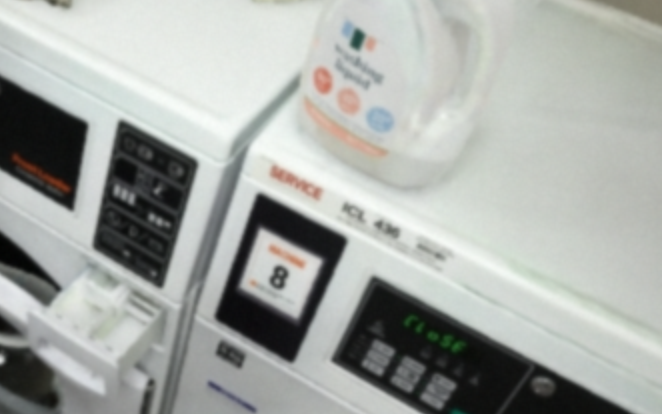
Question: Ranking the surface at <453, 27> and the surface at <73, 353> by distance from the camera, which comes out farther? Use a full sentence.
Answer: Between the surface at <453, 27> and the surface at <73, 353>, the greater distance from the camera belongs to the surface at <73, 353>.

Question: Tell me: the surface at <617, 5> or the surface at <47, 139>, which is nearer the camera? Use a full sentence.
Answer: Between the surface at <617, 5> and the surface at <47, 139>, the one that comes first in depth is the surface at <47, 139>.

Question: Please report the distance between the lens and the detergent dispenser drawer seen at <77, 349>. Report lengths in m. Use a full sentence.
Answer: The distance between the lens and the detergent dispenser drawer seen at <77, 349> is 0.894 m.

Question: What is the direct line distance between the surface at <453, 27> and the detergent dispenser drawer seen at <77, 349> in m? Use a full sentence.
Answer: The vector from the surface at <453, 27> to the detergent dispenser drawer seen at <77, 349> has a length of 0.557 m.

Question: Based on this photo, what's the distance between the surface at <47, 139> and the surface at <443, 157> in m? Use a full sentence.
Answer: The segment joining the surface at <47, 139> and the surface at <443, 157> has a length of 0.469 m.

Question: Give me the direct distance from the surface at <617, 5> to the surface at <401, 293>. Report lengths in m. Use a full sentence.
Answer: The direct distance between the surface at <617, 5> and the surface at <401, 293> works out to 0.819 m.

